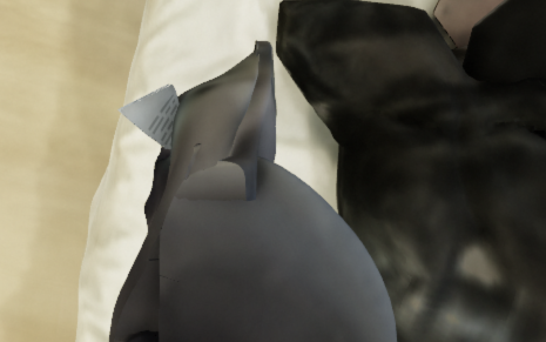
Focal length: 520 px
Question: The spot at pixel (5, 176) from the spot at pixel (14, 255), distance? (in cm) Format: JSON
Answer: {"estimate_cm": 19.0}

Question: The spot at pixel (302, 234) is how far from the camera? (in cm) Format: JSON
Answer: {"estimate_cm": 15.9}

Question: Of the spot at pixel (395, 334) and the spot at pixel (60, 195), which has the smaller depth? Format: JSON
Answer: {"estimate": "spot at pixel (395, 334)"}

Question: What is the depth value of the spot at pixel (5, 176)? (in cm) Format: JSON
Answer: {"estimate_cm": 115.5}

Question: For the spot at pixel (14, 255) and the spot at pixel (206, 0), whose distance to the camera is larger? Format: JSON
Answer: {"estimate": "spot at pixel (14, 255)"}

Question: I need to know if the spot at pixel (364, 330) is closer than 7 centimetres to the camera. Format: JSON
Answer: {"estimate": false}

